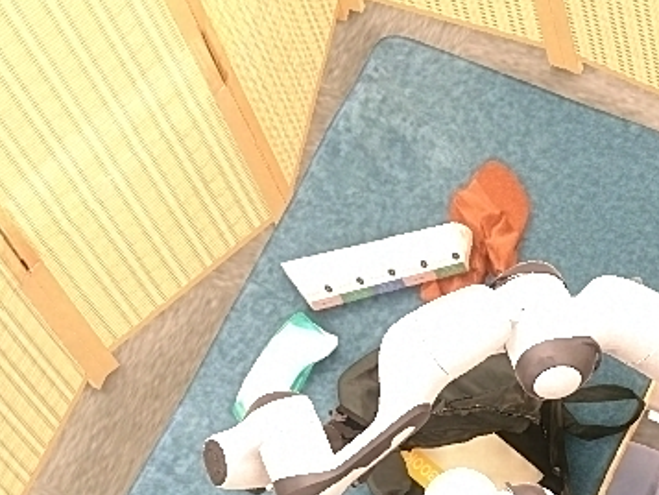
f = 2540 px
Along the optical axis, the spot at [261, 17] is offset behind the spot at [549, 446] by 2.2 ft.
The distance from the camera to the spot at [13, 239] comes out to 14.9 ft.
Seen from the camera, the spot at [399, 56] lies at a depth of 14.6 ft.
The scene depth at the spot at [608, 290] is 11.6 ft.
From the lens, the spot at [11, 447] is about 15.9 ft away.
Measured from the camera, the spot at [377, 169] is 14.3 ft away.
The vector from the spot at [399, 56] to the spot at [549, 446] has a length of 2.5 ft.
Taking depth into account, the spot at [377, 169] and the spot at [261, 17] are 1.8 ft apart.
